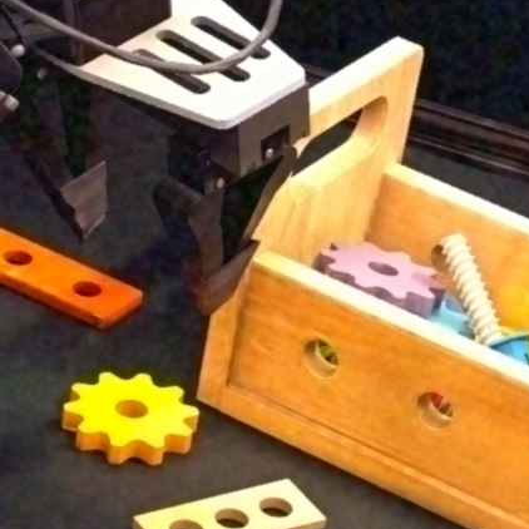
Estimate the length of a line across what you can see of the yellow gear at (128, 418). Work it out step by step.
True size ≈ 5.4 cm
Endpoints: (62, 416), (198, 421)
Size in the image = √((198 - 62)² + (421 - 416)²) = 136 px
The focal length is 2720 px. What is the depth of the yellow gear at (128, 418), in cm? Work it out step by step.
Distance from the camera = focal length × true size / size in the image = 2720 × 5.4 / 136 = 108.0 cm
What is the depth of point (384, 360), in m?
1.072
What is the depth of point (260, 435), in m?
1.107
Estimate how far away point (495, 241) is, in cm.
115.7
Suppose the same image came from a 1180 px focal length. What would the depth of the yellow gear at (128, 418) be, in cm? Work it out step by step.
Distance from the camera = focal length × true size / size in the image = 1180 × 5.4 / 136 = 46.9 cm
